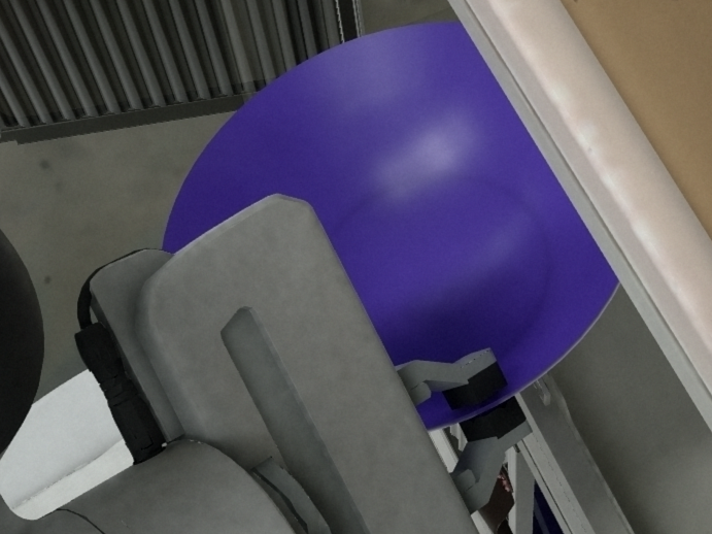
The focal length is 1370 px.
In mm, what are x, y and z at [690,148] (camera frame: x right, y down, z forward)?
(83, -29, 343)

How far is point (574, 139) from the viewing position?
1.237 feet

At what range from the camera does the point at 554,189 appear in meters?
0.574

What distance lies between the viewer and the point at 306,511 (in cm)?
41.8

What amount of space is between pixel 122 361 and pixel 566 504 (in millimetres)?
248

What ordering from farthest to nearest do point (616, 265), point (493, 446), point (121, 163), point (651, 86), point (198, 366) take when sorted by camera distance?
point (121, 163) → point (493, 446) → point (198, 366) → point (616, 265) → point (651, 86)

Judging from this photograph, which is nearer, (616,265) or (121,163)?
(616,265)

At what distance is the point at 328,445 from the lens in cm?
44.1

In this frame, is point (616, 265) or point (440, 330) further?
point (440, 330)

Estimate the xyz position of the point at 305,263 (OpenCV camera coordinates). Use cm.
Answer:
(-1.7, -0.1, 45.2)

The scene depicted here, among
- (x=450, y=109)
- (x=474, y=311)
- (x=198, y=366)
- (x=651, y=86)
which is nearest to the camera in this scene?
(x=651, y=86)

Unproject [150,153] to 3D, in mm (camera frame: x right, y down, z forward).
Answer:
(-344, -191, 2296)

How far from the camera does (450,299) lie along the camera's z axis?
0.575 meters

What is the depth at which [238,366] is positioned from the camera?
0.434 m

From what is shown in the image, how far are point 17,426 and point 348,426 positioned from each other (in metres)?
0.144

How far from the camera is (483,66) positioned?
59.2cm

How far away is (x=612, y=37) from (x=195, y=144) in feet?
6.448

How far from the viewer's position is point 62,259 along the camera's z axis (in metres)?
2.207

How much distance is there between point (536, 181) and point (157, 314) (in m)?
0.218

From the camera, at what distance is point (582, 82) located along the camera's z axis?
0.382 metres

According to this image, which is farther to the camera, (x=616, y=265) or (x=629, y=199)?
(x=616, y=265)

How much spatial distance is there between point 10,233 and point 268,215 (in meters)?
1.869

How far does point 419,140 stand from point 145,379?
225 millimetres
